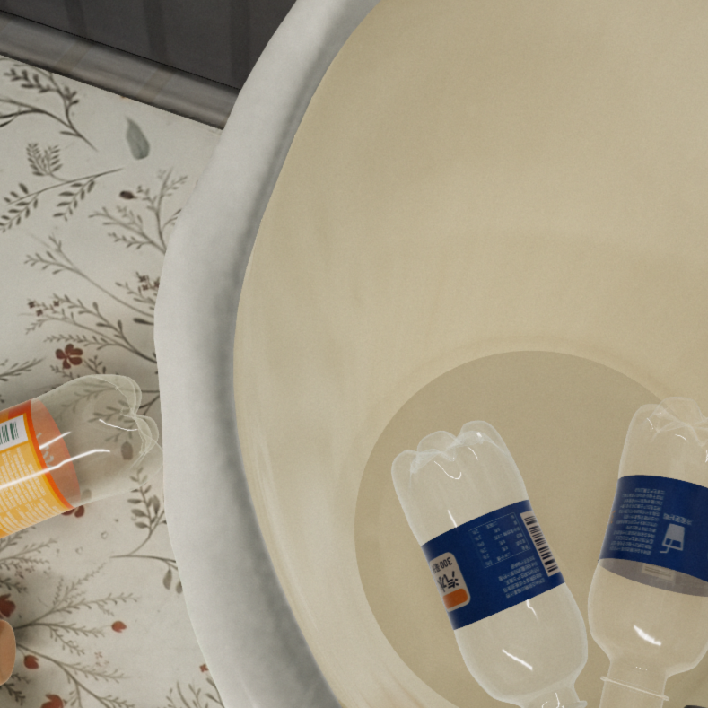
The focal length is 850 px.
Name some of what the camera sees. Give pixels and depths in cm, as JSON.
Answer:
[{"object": "clear plastic bottle", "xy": [83, 460], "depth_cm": 40.2}]

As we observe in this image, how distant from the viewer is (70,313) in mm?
488

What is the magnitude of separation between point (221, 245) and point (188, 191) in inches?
14.29

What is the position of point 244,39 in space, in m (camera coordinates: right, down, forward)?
(-0.064, -0.185, 0.514)

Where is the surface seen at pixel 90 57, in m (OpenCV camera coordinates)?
(-0.167, -0.188, 0.556)

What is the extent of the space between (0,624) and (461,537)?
8.52 inches

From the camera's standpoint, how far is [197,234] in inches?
6.54

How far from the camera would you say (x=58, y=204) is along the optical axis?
511 millimetres

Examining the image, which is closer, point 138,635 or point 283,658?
point 283,658

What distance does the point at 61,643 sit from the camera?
1.404 feet

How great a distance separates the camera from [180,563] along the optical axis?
15.0 centimetres

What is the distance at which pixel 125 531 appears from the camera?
447 mm

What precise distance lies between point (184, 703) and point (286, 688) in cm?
31.2

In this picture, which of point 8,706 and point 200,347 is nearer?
point 200,347

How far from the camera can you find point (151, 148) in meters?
0.525

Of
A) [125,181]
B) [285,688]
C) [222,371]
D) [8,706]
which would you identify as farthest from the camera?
[125,181]

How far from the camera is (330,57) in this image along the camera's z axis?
0.189 m

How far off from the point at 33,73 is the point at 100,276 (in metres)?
0.147
